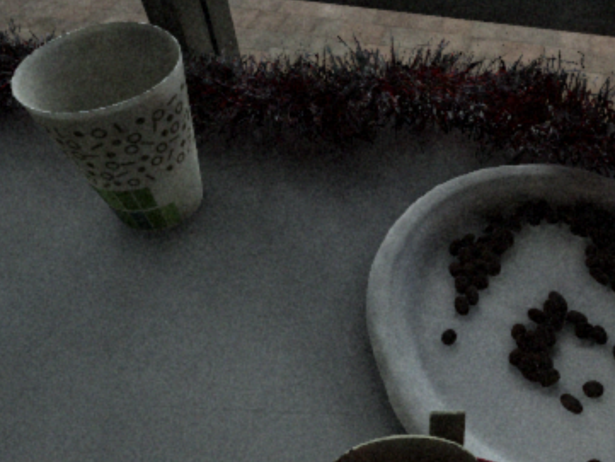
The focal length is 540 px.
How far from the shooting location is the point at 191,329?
0.33m

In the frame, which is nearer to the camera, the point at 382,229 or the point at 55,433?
the point at 55,433

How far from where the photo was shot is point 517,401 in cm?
27.8

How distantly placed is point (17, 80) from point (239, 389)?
206 millimetres

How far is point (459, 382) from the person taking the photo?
288 millimetres

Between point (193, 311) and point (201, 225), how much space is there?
6.5 cm

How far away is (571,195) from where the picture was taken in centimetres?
33.9

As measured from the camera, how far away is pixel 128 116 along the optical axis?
0.954 feet

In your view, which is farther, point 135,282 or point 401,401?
point 135,282

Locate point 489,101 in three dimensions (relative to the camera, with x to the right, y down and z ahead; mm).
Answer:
(137, -97, 377)

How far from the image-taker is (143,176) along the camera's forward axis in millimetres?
331

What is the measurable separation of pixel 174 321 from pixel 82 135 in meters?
0.12

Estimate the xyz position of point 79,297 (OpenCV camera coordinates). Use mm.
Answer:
(-136, 38, 355)

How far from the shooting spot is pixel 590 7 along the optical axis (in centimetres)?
43.0

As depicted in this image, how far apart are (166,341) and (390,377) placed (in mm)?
133

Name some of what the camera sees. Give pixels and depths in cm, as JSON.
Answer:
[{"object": "white plate", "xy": [578, 236], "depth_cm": 33.4}, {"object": "patterned paper cup", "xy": [132, 159], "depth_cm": 31.6}]

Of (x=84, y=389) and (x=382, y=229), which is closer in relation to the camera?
(x=84, y=389)

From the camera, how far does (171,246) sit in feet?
1.22
